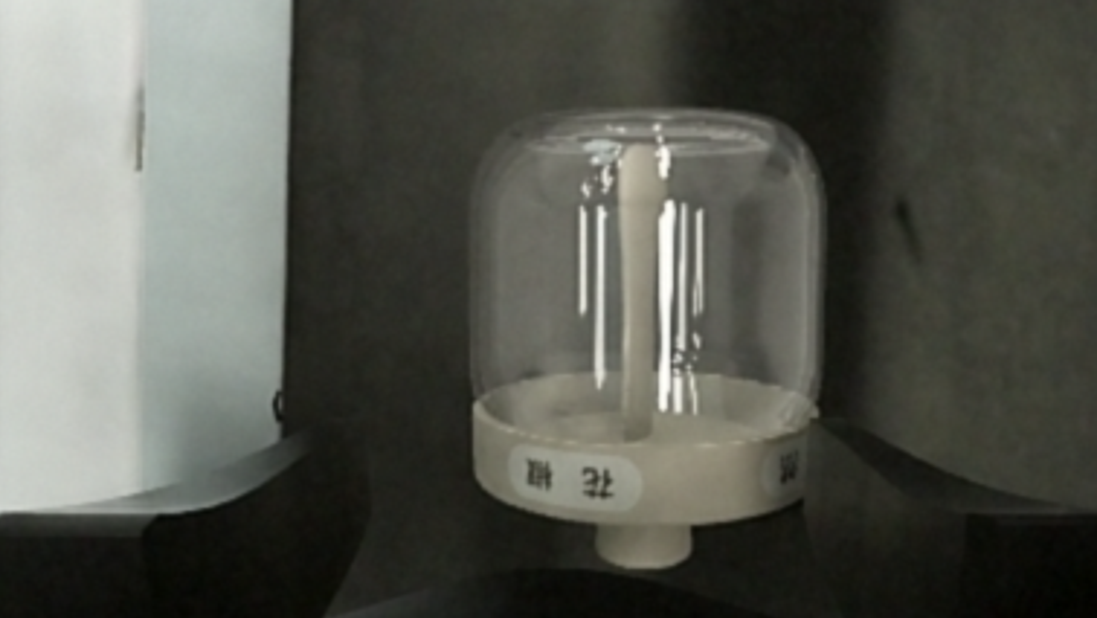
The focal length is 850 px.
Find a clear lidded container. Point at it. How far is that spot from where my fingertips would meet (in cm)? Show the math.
Where the fingertips would meet: pixel (586, 467), depth ~ 16.5 cm
Clear lidded container: pixel (654, 248), depth ~ 15.6 cm
Forward = object depth - fingertip depth = 15.6 - 16.5 = -0.9 cm
Right of the fingertips ~ 1.3 cm
Down from the fingertips ~ -4.2 cm
Straight-line distance = sqrt(forward**2 + right**2 + down**2) = sqrt((-0.9)**2 + 1.3**2 + (-4.2)**2) = 4.5 cm
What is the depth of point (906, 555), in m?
0.114
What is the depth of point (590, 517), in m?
0.164
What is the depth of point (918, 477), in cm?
12.5
